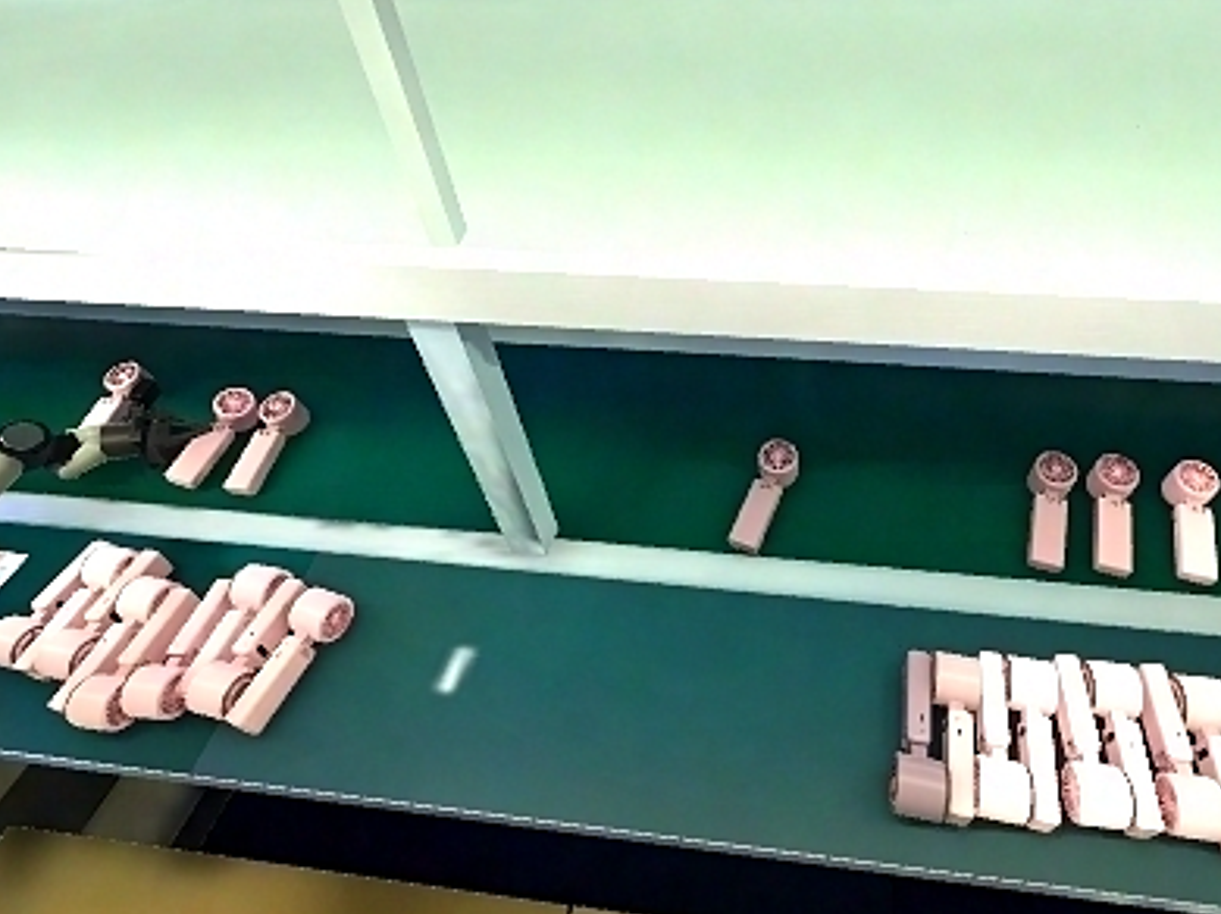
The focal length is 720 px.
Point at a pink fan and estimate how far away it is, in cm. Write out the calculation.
Location: (233, 414)
Edge pixels: (185, 488), (248, 391)
Size in the image = sqrt((248 - 185)^2 + (488 - 391)^2) = 116 px
True size ≈ 18.3 cm
Distance = focal length * true size / size in the image = 720 * 18.3 / 116 = 113.6 cm
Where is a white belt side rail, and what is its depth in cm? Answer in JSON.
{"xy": [790, 580], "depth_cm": 101.4}
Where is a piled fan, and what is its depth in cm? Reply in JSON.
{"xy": [314, 611], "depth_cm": 94.0}
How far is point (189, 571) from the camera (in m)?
1.060
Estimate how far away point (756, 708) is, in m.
0.893
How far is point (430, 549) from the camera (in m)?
1.070
